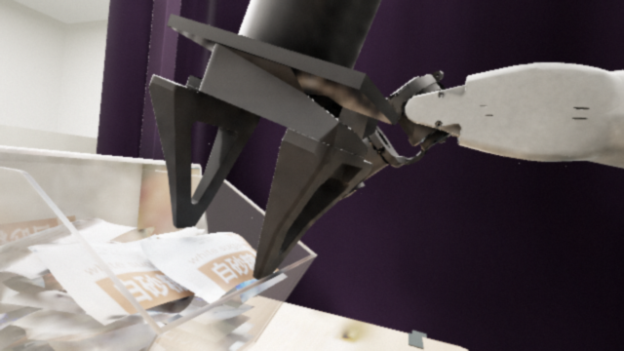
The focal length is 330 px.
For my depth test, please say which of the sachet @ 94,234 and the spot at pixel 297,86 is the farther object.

sachet @ 94,234

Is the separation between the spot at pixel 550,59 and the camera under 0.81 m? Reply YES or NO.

NO

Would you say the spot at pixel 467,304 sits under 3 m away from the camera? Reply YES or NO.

YES

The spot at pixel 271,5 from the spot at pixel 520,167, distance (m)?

1.47

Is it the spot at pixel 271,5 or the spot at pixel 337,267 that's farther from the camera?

spot at pixel 337,267

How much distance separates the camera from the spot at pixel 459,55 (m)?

1.40

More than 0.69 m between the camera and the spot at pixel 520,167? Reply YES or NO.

YES

